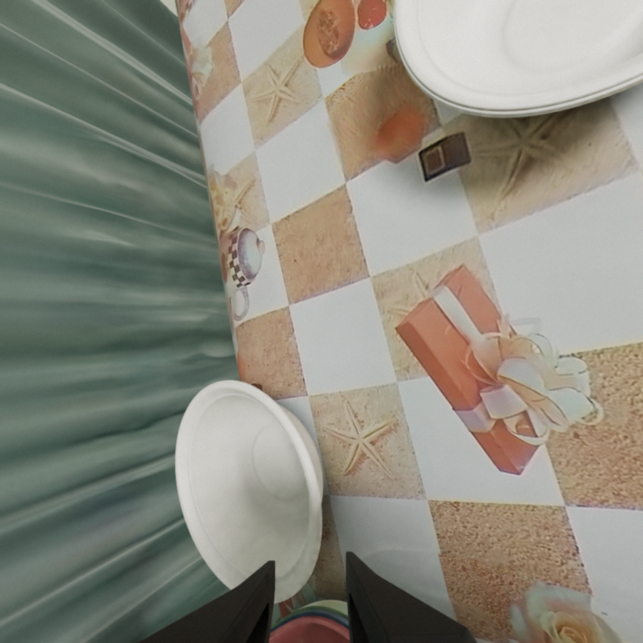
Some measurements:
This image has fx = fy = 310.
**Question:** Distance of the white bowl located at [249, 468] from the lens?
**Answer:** 10.0 inches

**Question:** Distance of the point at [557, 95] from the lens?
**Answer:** 4.2 inches

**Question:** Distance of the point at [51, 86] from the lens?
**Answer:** 24.5 inches

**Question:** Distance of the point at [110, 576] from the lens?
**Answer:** 18.4 inches

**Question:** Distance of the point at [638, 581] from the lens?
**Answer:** 5.0 inches

